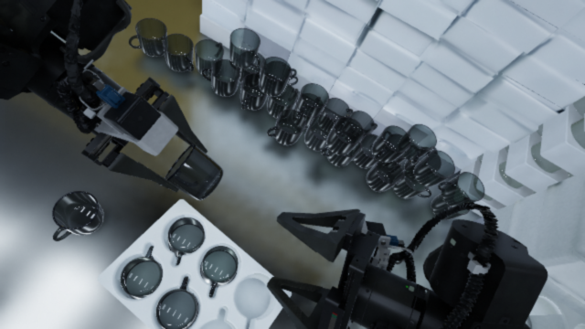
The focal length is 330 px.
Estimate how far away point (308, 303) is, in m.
0.515
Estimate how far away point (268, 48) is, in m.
0.641
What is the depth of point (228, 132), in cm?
61.1
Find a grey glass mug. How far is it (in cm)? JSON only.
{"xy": [184, 313], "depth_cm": 41.9}
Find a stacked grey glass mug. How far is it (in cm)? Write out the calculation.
Pixel: (394, 145)
Edge pixels: (379, 135), (400, 155)
Size in pixels = √((400 − 379)² + (155 − 135)²) = 29 px
Real size ≈ 4.9 cm
Depth = focal length × real size ÷ size in pixels = 330 × 4.9 ÷ 29 = 55.8 cm
